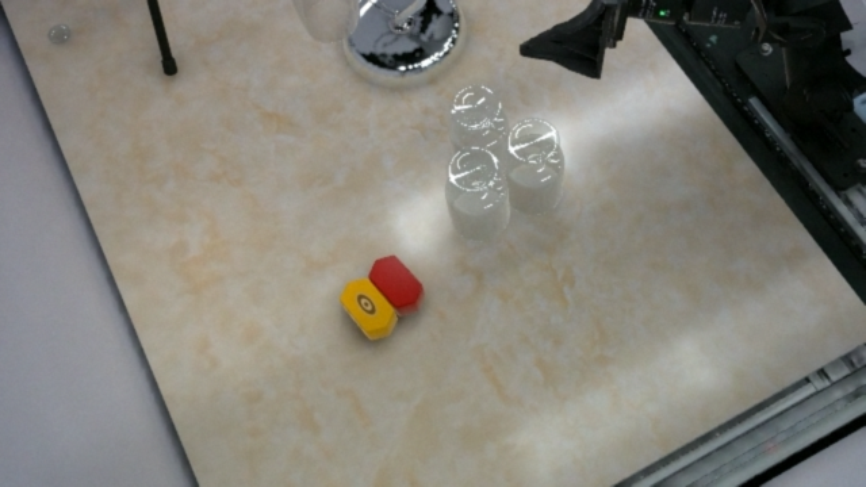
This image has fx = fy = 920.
The length of the yellow toy block at 368,318 is about 7.1 cm.
The estimated width of the yellow toy block at 368,318 is 3.8 cm.
In reality, the clear wine glass at 470,214 is 6.7 cm wide.
